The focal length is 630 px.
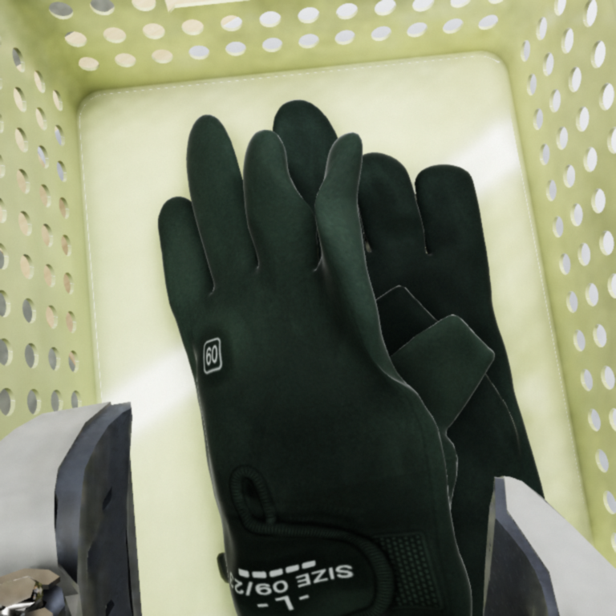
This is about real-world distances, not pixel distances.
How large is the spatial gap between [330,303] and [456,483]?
0.09 m

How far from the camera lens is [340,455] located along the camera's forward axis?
0.665 feet

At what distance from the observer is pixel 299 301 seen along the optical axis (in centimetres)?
21.2

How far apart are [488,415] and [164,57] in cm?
21.6

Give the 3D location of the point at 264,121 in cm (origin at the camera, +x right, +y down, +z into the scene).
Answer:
(-1.9, -7.9, 26.8)

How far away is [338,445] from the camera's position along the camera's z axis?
0.665 ft

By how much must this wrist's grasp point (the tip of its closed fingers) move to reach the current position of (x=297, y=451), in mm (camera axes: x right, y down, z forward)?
(-5, 13, 87)

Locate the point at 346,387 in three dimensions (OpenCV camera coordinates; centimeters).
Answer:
(1.3, 2.6, 20.5)

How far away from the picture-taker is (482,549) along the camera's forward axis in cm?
23.2

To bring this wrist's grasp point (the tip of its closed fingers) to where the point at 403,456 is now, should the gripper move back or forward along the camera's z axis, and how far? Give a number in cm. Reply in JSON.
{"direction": "forward", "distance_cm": 8.3}

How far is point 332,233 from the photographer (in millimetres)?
197

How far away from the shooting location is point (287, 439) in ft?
0.68

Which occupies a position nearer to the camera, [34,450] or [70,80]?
[34,450]

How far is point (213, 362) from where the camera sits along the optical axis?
22.0 cm

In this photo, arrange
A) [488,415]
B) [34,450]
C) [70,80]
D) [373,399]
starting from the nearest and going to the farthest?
[34,450]
[373,399]
[488,415]
[70,80]

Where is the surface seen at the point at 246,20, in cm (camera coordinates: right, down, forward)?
(-2.3, -10.8, 23.8)

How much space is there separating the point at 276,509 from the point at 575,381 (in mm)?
124

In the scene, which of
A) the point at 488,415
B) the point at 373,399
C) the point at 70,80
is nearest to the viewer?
the point at 373,399

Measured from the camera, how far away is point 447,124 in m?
0.27

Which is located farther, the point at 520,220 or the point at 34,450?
the point at 520,220

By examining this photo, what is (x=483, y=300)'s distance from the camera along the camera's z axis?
9.86 inches

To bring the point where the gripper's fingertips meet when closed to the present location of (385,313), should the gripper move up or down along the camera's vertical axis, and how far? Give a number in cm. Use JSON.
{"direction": "up", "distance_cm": 3.2}

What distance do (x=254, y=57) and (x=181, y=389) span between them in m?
0.14

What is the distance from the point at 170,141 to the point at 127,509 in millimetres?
201

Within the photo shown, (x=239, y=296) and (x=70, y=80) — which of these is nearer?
(x=239, y=296)

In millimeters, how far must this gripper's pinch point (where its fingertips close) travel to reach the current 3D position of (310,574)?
107

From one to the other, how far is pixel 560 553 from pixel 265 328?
0.14 metres
